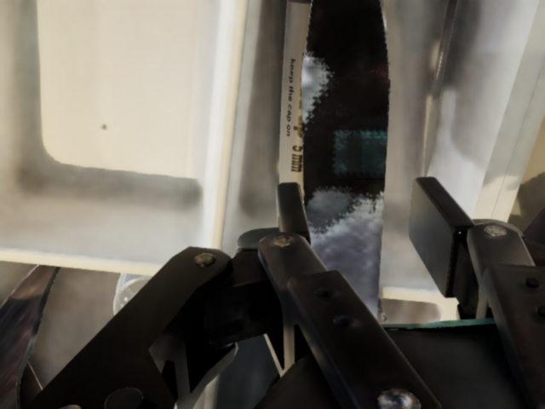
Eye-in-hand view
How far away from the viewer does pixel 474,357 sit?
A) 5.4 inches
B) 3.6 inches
B)
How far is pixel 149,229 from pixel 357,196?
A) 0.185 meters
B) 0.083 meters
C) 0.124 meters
B)
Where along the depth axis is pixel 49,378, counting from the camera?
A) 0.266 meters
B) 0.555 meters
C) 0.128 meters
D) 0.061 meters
A)
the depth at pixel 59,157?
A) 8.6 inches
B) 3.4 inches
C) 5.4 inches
A)
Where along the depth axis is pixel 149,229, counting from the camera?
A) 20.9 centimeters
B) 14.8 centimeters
A)
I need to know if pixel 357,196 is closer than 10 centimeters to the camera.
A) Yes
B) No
B)
